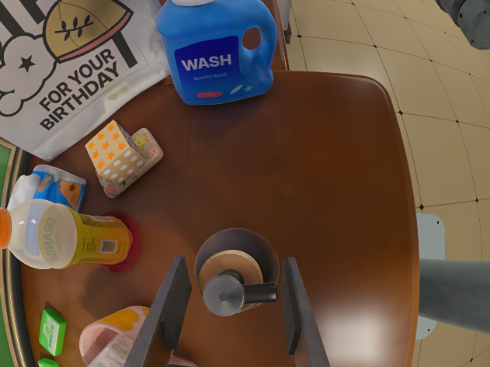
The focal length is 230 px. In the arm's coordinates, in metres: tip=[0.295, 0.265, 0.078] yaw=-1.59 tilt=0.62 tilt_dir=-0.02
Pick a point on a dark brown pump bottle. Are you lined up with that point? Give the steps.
Dark brown pump bottle: at (234, 248)
Going straight down, the gripper lands at: (235, 274)
Error right in the image ~ -0.001 m
Error up in the image ~ 0.017 m
Image right, in the arm's axes = (cos(yaw), sin(yaw)) = (cos(-1.59), sin(-1.59)) = (-0.019, -1.000)
Image up, in the arm's axes = (-sin(yaw), cos(yaw)) = (1.000, -0.019)
Move = error right * image right + error up * image up = -0.001 * (-0.019, -1.000) + 0.017 * (1.000, -0.019) = (0.017, 0.001) m
New position = tip + move = (0.295, 0.265) + (0.017, 0.001) = (0.312, 0.266) m
Distance to move = sqrt(0.017**2 + 0.001**2) = 0.017 m
Lined up (within 0.02 m)? 0.017 < 0.02, so yes
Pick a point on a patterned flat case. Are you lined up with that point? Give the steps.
Patterned flat case: at (148, 153)
Going straight down, the gripper lands at: (235, 274)
Error right in the image ~ -0.136 m
Error up in the image ~ 0.141 m
Image right, in the arm's axes = (cos(yaw), sin(yaw)) = (cos(-1.59), sin(-1.59)) = (-0.019, -1.000)
Image up, in the arm's axes = (-sin(yaw), cos(yaw)) = (1.000, -0.019)
Move = error right * image right + error up * image up = -0.136 * (-0.019, -1.000) + 0.141 * (1.000, -0.019) = (0.144, 0.133) m
New position = tip + move = (0.295, 0.265) + (0.144, 0.133) = (0.439, 0.398) m
Distance to move = sqrt(0.144**2 + 0.133**2) = 0.196 m
Lined up (within 0.02 m)? 0.196 >= 0.02, so no
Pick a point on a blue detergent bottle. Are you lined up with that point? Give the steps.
Blue detergent bottle: at (221, 8)
Going straight down, the gripper lands at: (235, 274)
Error right in the image ~ -0.019 m
Error up in the image ~ 0.240 m
Image right, in the arm's axes = (cos(yaw), sin(yaw)) = (cos(-1.59), sin(-1.59)) = (-0.019, -1.000)
Image up, in the arm's axes = (-sin(yaw), cos(yaw)) = (1.000, -0.019)
Move = error right * image right + error up * image up = -0.019 * (-0.019, -1.000) + 0.240 * (1.000, -0.019) = (0.240, 0.014) m
New position = tip + move = (0.295, 0.265) + (0.240, 0.014) = (0.535, 0.279) m
Distance to move = sqrt(0.240**2 + 0.014**2) = 0.240 m
Lined up (within 0.02 m)? 0.240 >= 0.02, so no
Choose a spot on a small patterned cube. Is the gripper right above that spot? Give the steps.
Small patterned cube: at (111, 143)
Going straight down, the gripper lands at: (235, 274)
Error right in the image ~ -0.166 m
Error up in the image ~ 0.135 m
Image right, in the arm's axes = (cos(yaw), sin(yaw)) = (cos(-1.59), sin(-1.59)) = (-0.019, -1.000)
Image up, in the arm's axes = (-sin(yaw), cos(yaw)) = (1.000, -0.019)
Move = error right * image right + error up * image up = -0.166 * (-0.019, -1.000) + 0.135 * (1.000, -0.019) = (0.138, 0.163) m
New position = tip + move = (0.295, 0.265) + (0.138, 0.163) = (0.433, 0.428) m
Distance to move = sqrt(0.138**2 + 0.163**2) = 0.214 m
Lined up (within 0.02 m)? 0.214 >= 0.02, so no
